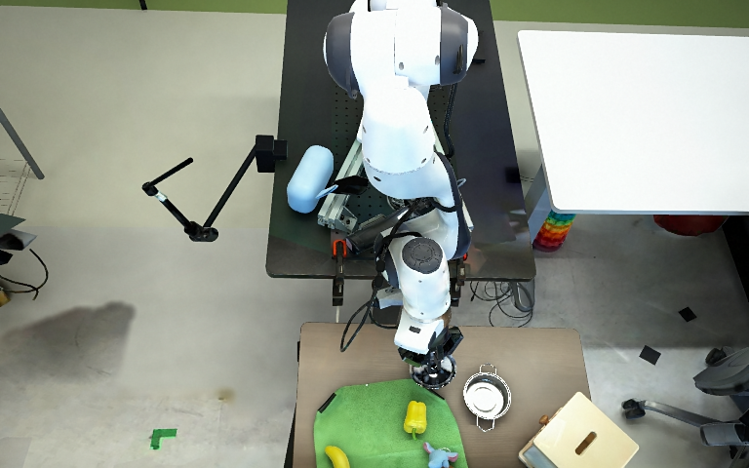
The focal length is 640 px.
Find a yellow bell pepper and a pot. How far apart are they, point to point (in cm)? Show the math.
Yellow bell pepper: at (417, 422), depth ≈ 126.6 cm
Pot: at (483, 401), depth ≈ 134.9 cm
Offset in the image plane ≈ 14.5 cm
Depth offset = 134.9 - 126.6 = 8.3 cm
Straight-line distance = √(offset in the image plane² + depth offset²) = √(14.5² + 8.3²) = 16.7 cm
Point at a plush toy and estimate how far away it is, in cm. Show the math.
Location: (442, 458)
Opposite edges: (429, 455), (458, 455)
Apparent span = 458 - 429 = 29 px
Physical span ≈ 5.7 cm
Distance = focal length × physical span / apparent span = 640 × 5.7 / 29 = 125.8 cm
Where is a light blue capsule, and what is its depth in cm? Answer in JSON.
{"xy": [320, 163], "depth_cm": 143.7}
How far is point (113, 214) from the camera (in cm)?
232.8
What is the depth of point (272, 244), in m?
1.424
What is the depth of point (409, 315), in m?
1.154
